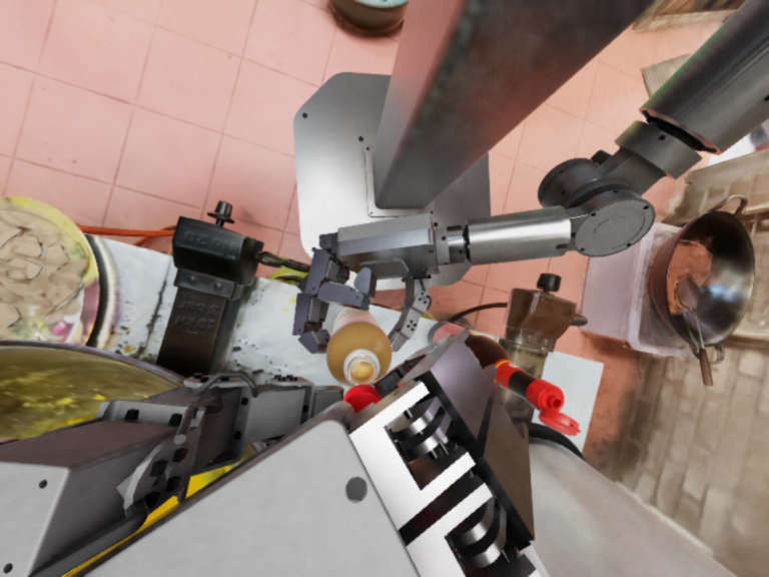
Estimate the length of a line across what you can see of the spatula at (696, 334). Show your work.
Physical size ≈ 41.9 cm
Edges: (685, 276), (707, 385)
Size in pixels = √((707 − 685)² + (385 − 276)²) = 111 px
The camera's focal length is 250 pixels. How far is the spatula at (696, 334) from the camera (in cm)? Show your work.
Distance from the camera = focal length × physical size ÷ size in pixels = 250 × 41.9 ÷ 111 = 94.4 cm
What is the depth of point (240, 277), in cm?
38.7
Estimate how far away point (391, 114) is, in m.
0.389
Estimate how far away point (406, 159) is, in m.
0.372
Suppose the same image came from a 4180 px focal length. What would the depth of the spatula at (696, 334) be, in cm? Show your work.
Distance from the camera = focal length × physical size ÷ size in pixels = 4180 × 41.9 ÷ 111 = 1577.9 cm
